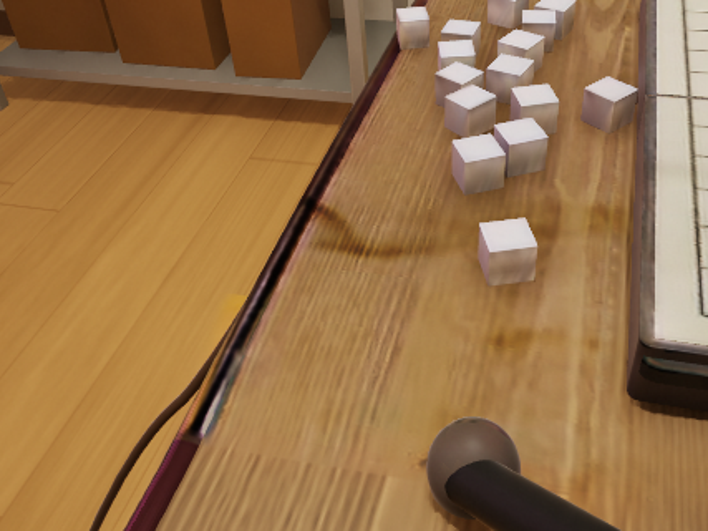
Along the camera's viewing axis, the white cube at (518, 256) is 17.4 cm out.
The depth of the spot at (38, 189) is 159.9 cm.
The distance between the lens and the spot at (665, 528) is 13.1 cm.
